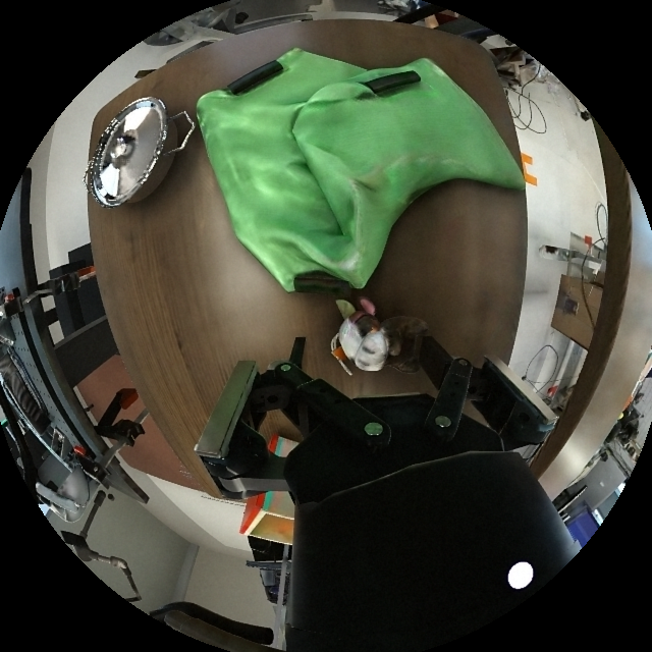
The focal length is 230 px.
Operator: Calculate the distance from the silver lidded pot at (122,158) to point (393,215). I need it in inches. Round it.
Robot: 9 inches
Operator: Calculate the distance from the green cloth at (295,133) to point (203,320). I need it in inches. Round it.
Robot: 7 inches
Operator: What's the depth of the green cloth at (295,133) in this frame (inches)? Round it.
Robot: 5 inches
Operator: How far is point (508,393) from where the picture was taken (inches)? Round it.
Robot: 3 inches
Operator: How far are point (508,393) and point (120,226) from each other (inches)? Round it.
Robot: 13 inches
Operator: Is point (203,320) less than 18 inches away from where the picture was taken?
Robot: yes
